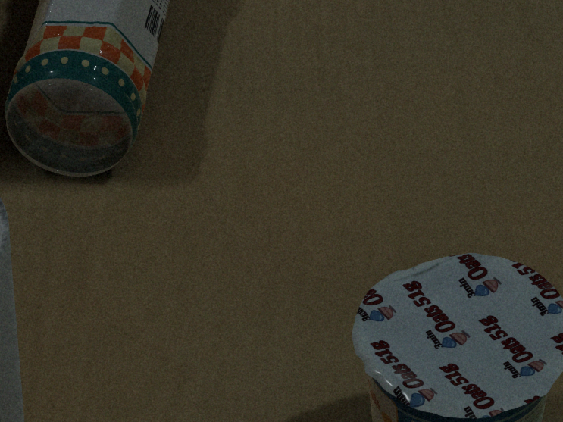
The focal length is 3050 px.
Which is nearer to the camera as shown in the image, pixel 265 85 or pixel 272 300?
pixel 272 300

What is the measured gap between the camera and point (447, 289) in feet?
4.459

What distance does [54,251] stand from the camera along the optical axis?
1492 mm

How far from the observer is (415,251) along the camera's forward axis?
1.491m

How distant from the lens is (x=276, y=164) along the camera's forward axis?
1.535m

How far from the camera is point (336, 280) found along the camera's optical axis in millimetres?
1477

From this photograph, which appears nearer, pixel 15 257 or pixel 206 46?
pixel 15 257

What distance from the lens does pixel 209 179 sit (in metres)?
1.528

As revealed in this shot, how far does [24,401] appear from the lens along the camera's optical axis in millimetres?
1422

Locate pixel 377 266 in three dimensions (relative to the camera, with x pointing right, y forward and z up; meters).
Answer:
(0.047, 1.483, -0.027)

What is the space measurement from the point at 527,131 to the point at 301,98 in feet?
0.385

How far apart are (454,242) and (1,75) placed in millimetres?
261

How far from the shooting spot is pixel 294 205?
151.4 centimetres

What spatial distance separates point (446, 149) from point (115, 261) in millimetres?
182

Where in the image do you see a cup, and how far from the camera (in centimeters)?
(475, 409), 130.6 centimeters

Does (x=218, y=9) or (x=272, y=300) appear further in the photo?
(x=218, y=9)

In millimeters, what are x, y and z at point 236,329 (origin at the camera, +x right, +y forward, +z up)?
(-22, 1454, -56)

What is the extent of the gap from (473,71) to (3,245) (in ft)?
1.765
